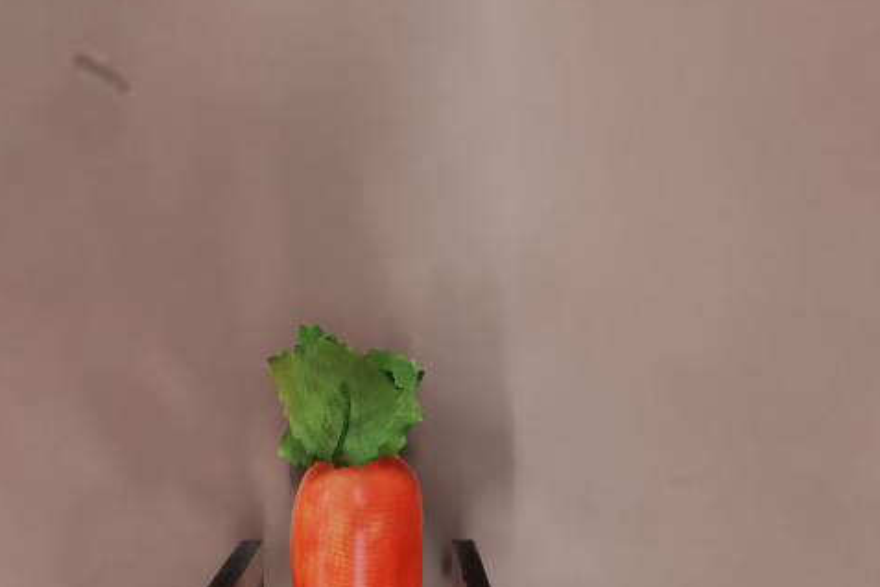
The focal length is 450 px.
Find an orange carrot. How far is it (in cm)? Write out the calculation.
Location: (338, 558)
Edges: (291, 528), (422, 523)
Size in the image = √((422 − 291)² + (528 − 523)²) = 131 px
Real size ≈ 3.7 cm
Depth = focal length × real size ÷ size in the image = 450 × 3.7 ÷ 131 = 12.7 cm
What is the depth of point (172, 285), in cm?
15.0
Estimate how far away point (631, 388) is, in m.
0.155
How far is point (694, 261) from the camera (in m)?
0.155
